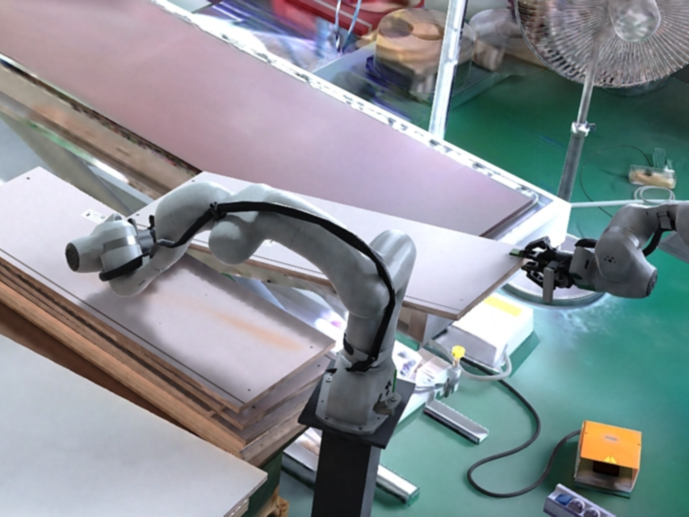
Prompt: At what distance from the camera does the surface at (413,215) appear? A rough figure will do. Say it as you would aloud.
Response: Four hundred fifty-nine centimetres.

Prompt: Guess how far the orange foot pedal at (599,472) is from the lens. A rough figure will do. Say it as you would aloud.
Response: Five hundred six centimetres.

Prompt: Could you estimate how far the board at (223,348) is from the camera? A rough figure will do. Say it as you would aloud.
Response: Three hundred ninety-seven centimetres.

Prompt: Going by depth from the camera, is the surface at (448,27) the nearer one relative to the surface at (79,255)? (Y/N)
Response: N.

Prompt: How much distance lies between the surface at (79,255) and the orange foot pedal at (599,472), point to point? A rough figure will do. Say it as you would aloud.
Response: One hundred ninety centimetres.

